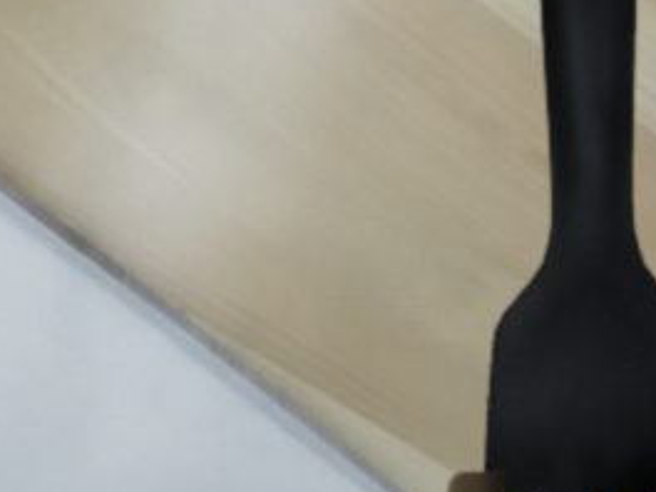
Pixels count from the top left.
**Question:** Not the pixel distance, the real one: how far is pixel [331, 299] from the black fork located at [577, 386]?
**Answer:** approx. 23.3 cm

**Question:** Not the pixel distance, the real one: how far is pixel [396, 142] from pixel [3, 398]?
**Answer:** approx. 11.4 cm

**Question:** Not the pixel distance, the real one: how far is pixel [649, 16] from pixel [557, 214]?
**Answer:** approx. 22.8 cm

**Question:** Not the pixel distance, the real one: how far is pixel [269, 403] from pixel [209, 289]?
**Answer:** approx. 3.4 cm

**Question:** Tell me: the black fork located at [577, 386] or pixel [396, 142], which is nearer the camera?
**Answer:** the black fork located at [577, 386]

**Question:** Can you tell how far pixel [557, 214] is from the camera?
**Answer:** approx. 20.0 cm

